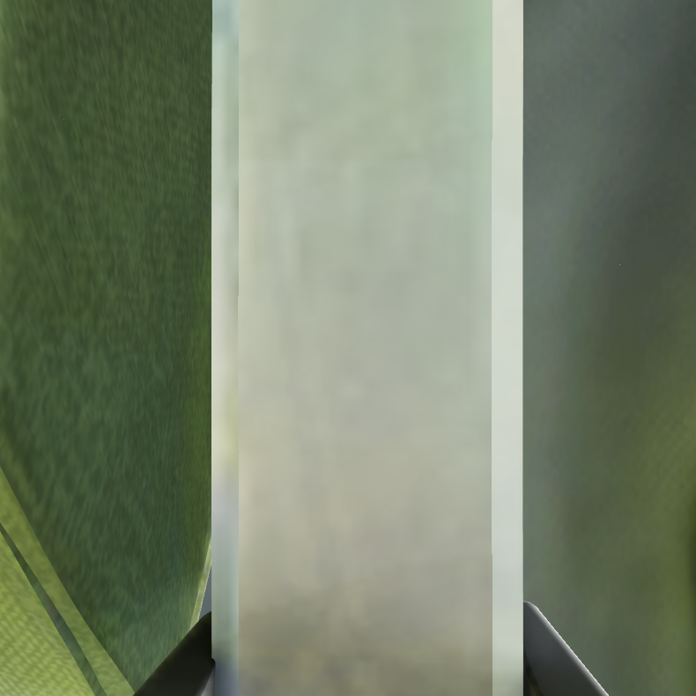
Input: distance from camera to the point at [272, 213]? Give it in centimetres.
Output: Estimated at 9.6 cm.
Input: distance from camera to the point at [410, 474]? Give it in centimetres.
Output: Estimated at 9.2 cm.
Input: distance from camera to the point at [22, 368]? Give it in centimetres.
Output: Estimated at 13.7 cm.
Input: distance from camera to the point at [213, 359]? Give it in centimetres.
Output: Estimated at 9.8 cm.
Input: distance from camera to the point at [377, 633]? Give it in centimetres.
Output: Estimated at 9.3 cm.
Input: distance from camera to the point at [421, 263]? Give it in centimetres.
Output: Estimated at 9.2 cm.
